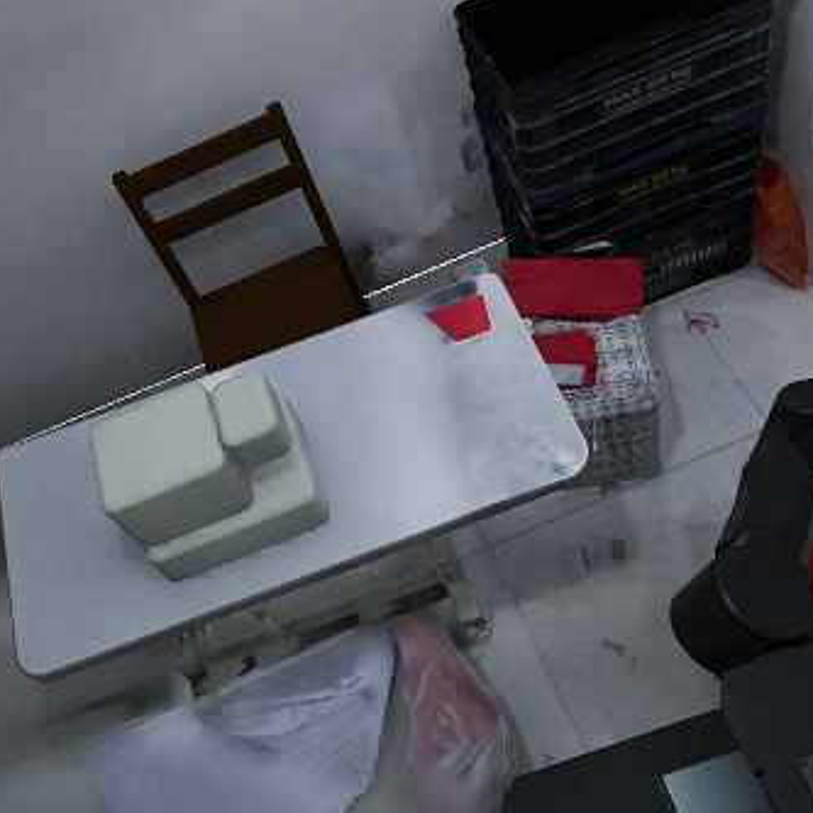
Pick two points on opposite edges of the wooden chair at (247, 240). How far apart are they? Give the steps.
Physical span ≈ 41.0 cm
Edges: (170, 275), (324, 207)
Apparent span = √((324 - 170)² + (275 - 207)²) = 168 px
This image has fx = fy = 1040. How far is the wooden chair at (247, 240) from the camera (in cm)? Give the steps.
Distance from the camera = focal length × physical span / apparent span = 1040 × 41.0 / 168 = 253.8 cm
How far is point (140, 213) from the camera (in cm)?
240.0
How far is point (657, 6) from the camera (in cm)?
241.5
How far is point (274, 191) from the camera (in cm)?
243.8
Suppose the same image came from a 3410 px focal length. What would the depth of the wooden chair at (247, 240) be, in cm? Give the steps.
Distance from the camera = focal length × physical span / apparent span = 3410 × 41.0 / 168 = 832.2 cm
